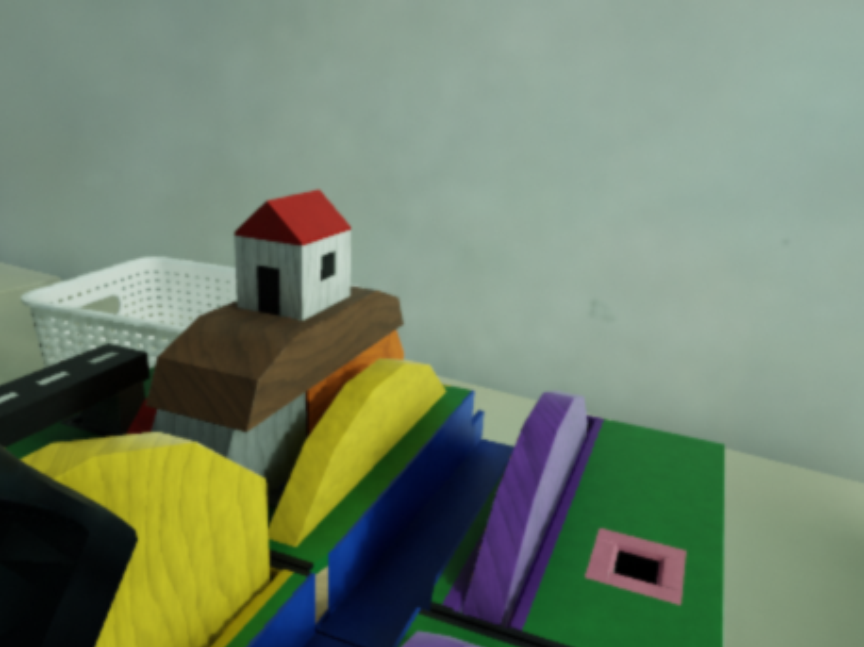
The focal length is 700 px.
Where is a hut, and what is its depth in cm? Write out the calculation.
Location: (276, 278)
Endpoints: (292, 194), (292, 318)
Size in the image = 318 − 194 = 124 px
Actual size ≈ 3.8 cm
Depth = focal length × actual size ÷ size in the image = 700 × 3.8 ÷ 124 = 21.5 cm
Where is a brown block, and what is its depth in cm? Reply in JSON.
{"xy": [246, 380], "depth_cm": 18.7}
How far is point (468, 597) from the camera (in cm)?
17.1
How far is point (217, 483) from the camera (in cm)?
14.9
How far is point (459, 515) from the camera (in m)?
0.248
